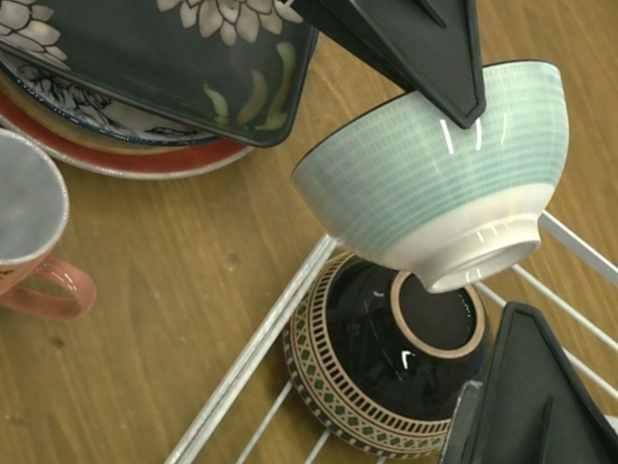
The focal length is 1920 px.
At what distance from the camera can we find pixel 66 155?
3.163ft

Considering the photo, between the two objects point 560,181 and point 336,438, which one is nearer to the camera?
point 336,438

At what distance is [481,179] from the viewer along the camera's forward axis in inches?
27.63

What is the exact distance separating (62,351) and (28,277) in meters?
0.042

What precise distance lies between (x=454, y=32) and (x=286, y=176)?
1.195 feet

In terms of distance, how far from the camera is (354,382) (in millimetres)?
943

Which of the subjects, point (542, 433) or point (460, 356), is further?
point (460, 356)

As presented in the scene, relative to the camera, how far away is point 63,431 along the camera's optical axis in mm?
932

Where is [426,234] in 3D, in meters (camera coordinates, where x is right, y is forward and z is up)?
(0.044, 0.712, -0.001)

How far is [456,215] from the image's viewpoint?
70.7 cm

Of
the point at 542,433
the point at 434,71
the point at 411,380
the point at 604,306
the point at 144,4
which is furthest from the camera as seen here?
the point at 604,306

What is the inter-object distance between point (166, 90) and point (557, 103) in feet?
0.994

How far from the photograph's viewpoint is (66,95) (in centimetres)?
96.6

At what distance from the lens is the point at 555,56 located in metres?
1.172

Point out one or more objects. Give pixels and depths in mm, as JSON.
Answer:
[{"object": "light green bowl", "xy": [478, 224], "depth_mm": 712}]

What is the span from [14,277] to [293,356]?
160 millimetres

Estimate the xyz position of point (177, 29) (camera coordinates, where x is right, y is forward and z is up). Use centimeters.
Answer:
(-6.9, 100.2, 10.6)

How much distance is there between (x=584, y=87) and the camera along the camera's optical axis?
1.172m
